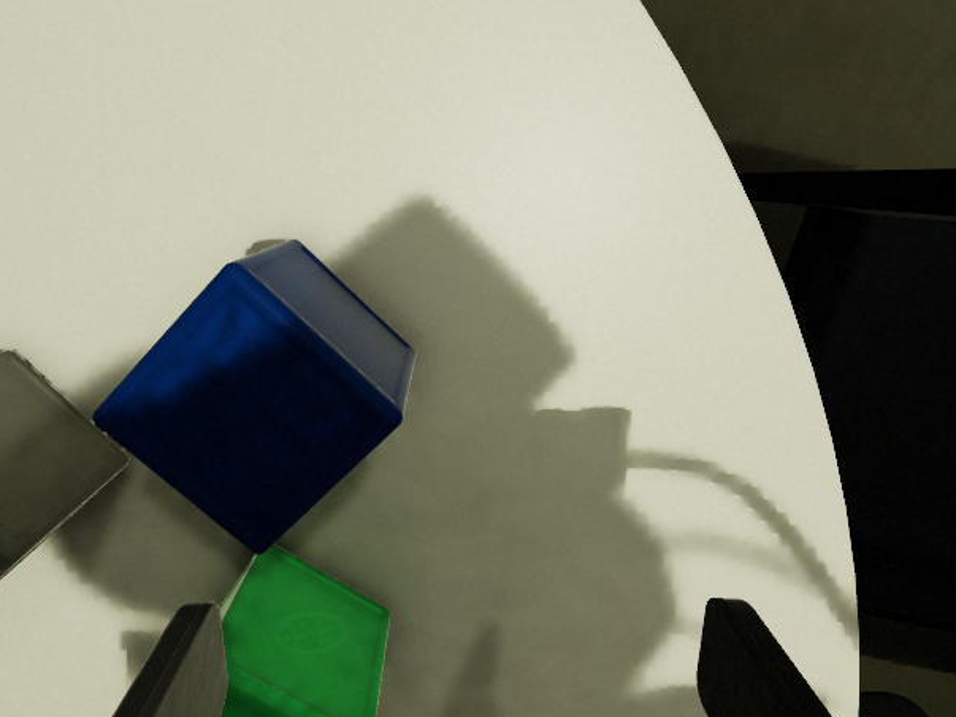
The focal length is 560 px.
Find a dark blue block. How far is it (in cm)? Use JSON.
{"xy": [243, 352], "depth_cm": 12.4}
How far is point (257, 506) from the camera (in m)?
0.134
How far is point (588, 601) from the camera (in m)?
0.199
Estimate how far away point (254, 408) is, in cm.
12.8
